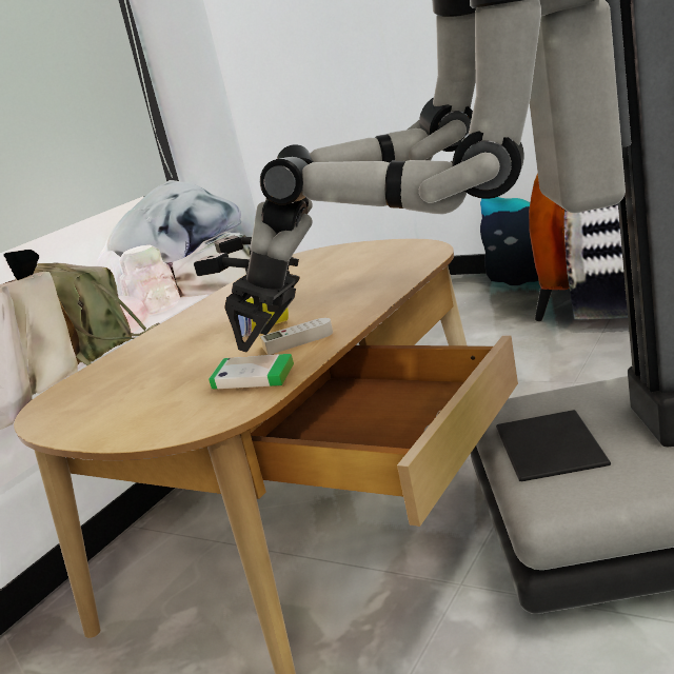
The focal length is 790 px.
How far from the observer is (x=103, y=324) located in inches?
67.45

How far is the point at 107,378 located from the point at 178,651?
48.8 cm

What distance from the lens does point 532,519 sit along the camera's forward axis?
118.5 cm

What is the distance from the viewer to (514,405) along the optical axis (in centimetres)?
153.3

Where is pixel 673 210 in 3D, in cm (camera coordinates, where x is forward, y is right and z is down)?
(118.1, 50.3, -19.0)

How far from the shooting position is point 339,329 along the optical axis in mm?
1385

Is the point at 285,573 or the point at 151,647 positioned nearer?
the point at 151,647

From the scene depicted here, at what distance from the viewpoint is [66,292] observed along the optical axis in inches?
65.74

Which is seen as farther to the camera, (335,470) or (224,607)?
(224,607)

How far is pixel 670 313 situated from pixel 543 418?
316mm

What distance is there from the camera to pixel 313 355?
129.1 cm

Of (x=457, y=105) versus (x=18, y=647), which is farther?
(x=18, y=647)

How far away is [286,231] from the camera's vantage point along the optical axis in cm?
114.4

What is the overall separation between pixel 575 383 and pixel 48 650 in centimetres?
133.4

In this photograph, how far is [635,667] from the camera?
1129 mm

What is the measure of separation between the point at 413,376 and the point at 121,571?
29.67 inches

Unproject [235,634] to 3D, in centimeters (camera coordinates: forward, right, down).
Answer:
(137.3, -17.7, 51.8)
